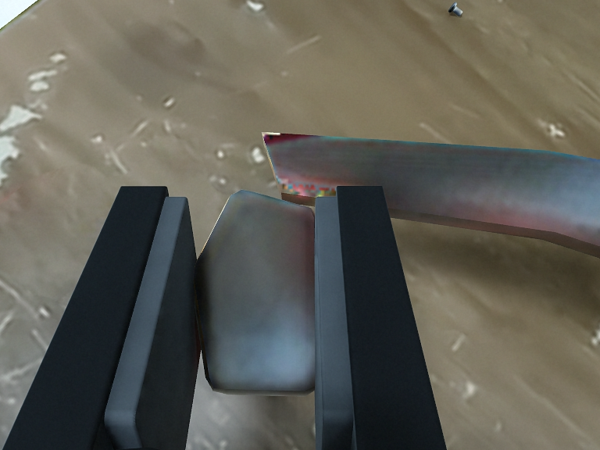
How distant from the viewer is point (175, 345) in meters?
0.08

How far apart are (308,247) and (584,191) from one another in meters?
0.05

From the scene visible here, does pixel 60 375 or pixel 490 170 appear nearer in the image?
pixel 60 375

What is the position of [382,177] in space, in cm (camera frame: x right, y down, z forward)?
(1.4, -0.8, 10.5)

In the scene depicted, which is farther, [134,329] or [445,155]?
[445,155]

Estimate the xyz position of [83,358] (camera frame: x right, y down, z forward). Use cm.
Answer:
(-2.2, 1.4, 6.2)

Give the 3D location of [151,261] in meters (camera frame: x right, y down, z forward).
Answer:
(-0.018, 0.005, 0.075)

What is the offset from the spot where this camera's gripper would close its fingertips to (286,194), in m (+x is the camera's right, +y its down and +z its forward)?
(0.005, -0.011, 0.010)

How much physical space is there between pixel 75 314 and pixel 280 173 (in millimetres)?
47

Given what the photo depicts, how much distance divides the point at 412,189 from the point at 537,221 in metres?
0.02

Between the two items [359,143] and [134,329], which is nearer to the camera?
[134,329]

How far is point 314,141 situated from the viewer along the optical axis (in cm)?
10.6

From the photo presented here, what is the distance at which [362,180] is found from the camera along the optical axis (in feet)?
0.34

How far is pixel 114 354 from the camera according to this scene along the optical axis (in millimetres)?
63

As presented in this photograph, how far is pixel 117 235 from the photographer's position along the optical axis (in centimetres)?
7.7

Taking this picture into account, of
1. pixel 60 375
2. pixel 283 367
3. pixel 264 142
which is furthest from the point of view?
pixel 264 142

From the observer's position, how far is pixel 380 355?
2.47 inches

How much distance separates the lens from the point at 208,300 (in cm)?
8.9

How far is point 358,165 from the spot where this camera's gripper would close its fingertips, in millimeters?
26

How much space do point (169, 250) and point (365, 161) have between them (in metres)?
0.04

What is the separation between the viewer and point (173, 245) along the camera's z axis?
0.08 metres

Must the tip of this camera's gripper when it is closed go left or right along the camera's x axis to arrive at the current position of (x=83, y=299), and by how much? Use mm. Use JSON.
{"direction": "left", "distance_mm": 18}

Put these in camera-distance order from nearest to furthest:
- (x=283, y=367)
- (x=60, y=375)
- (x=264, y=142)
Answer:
(x=60, y=375)
(x=283, y=367)
(x=264, y=142)

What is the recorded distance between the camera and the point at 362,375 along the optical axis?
61 mm

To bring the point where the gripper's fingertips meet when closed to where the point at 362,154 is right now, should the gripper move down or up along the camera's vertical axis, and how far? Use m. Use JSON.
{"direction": "up", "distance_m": 0.018}
